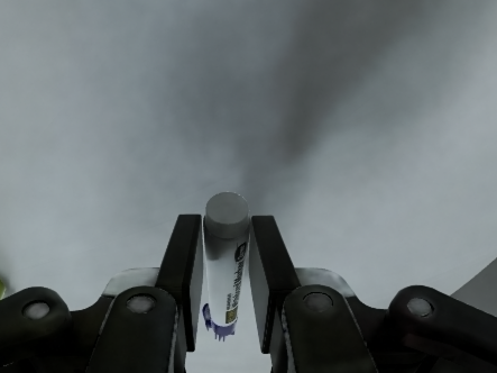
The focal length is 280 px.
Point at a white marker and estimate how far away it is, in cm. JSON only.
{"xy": [219, 216], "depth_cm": 7.7}
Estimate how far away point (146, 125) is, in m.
0.124
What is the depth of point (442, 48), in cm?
9.8
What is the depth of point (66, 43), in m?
0.100
